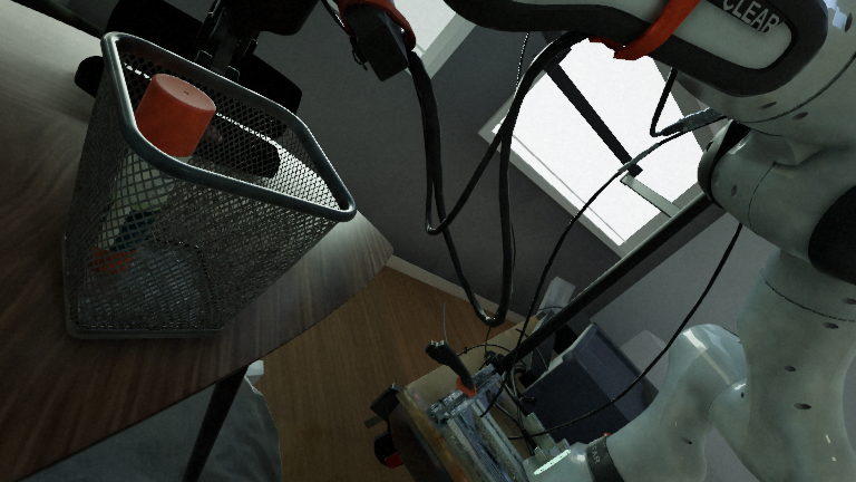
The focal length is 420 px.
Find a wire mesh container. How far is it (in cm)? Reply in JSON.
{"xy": [135, 298], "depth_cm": 17.9}
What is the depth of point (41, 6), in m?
1.311
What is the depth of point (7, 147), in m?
0.238
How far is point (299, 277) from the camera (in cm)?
32.3
